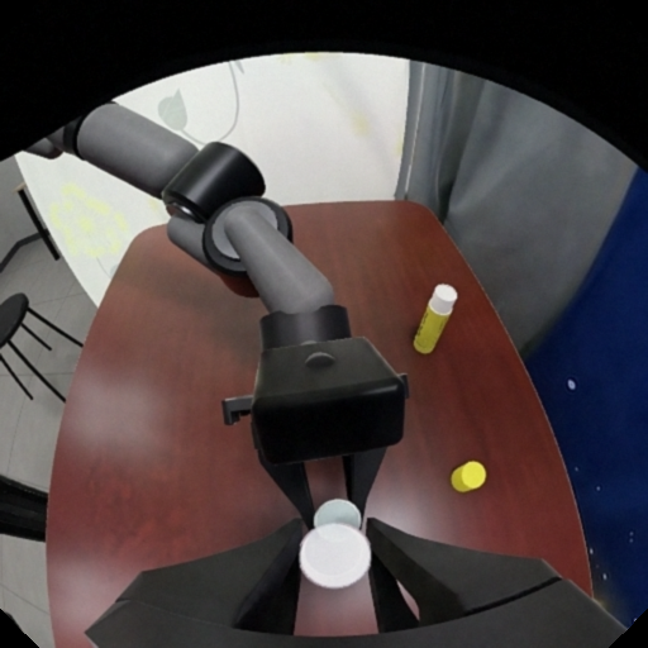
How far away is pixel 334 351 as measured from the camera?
9.9 centimetres

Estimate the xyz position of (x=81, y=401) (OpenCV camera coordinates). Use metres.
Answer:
(-0.308, 0.099, 0.280)

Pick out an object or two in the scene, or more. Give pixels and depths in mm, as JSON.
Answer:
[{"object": "yellow glue stick", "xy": [427, 341], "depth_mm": 310}, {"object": "yellow cylinder", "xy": [461, 477], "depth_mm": 219}]

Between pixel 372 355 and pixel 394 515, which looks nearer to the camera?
pixel 372 355

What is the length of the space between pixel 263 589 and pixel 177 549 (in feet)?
0.838

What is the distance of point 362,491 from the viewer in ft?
0.490

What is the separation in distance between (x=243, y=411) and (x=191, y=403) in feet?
0.456

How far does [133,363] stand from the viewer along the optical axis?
0.318 meters

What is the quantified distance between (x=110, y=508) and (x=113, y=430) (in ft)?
0.293

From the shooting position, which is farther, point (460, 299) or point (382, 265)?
point (382, 265)

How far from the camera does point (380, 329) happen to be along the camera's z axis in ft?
1.151

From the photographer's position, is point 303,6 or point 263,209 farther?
point 263,209

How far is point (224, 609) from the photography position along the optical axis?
2.5cm

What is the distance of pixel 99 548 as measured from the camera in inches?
6.96

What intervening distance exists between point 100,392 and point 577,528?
22.79 inches

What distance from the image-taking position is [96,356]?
32.3 cm

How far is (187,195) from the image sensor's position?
16.6 centimetres

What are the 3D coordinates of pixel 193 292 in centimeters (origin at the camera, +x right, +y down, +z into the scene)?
(-18.6, -4.4, 39.3)
